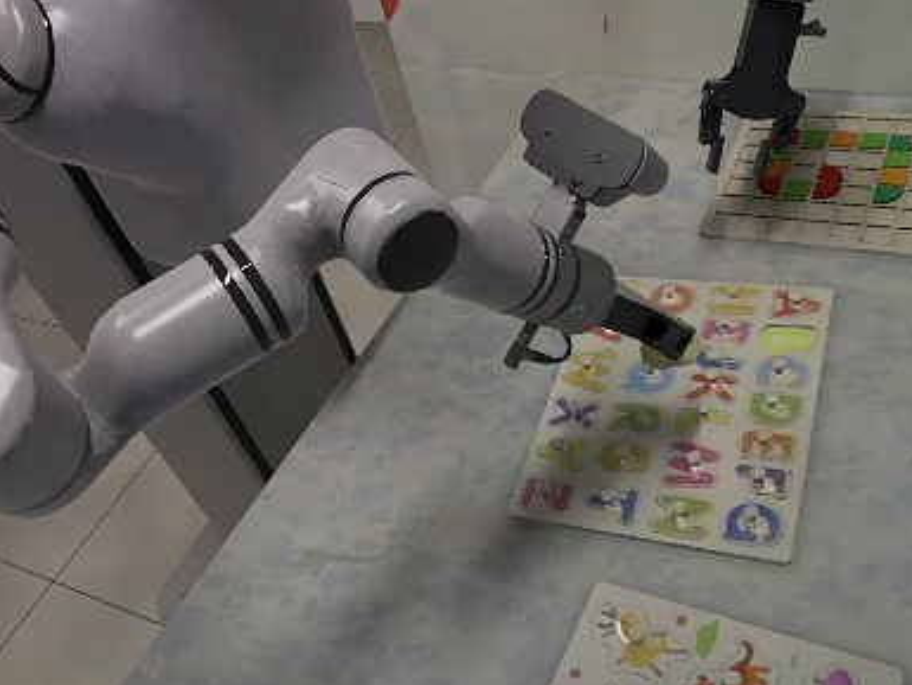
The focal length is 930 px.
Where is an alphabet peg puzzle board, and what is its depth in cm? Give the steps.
Location: (775, 337)
Edge pixels: (554, 383), (811, 428)
Size in pixels = sqrt((811 - 554)^2 + (428 - 383)^2) = 261 px
Actual size ≈ 22.7 cm
Distance = focal length * actual size / size in pixels = 930 * 22.7 / 261 = 80.9 cm
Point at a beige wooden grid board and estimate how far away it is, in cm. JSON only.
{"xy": [844, 216], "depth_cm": 92.8}
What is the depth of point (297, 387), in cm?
107.9
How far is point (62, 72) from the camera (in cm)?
55.7
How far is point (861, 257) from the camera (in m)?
0.891
